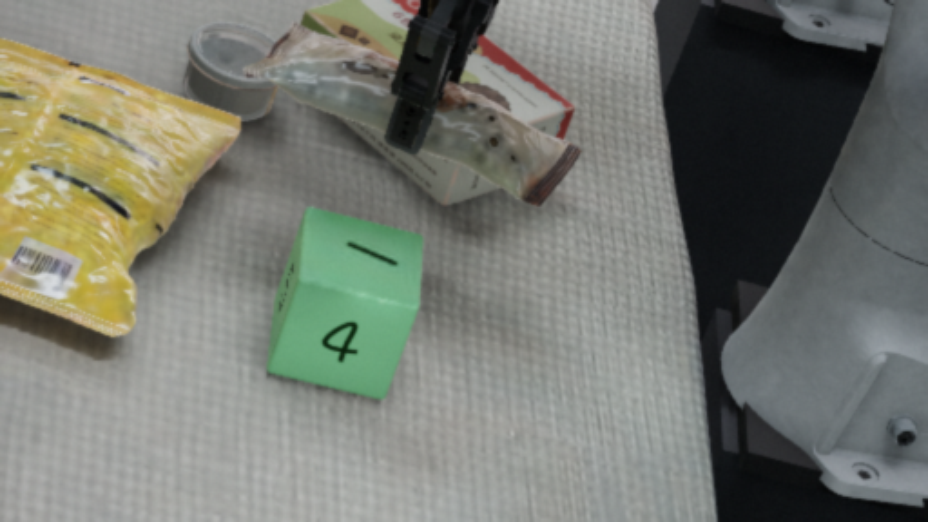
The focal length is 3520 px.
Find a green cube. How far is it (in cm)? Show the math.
Pixel: (327, 319)
Edge pixels: (326, 385), (367, 221)
Size in the image = √((367 − 326)² + (385 − 221)²) = 169 px
True size ≈ 9.6 cm
Depth = focal length × true size / size in the image = 3520 × 9.6 / 169 = 200.0 cm
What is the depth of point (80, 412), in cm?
187.7
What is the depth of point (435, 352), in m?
2.02
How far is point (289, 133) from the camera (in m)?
2.15
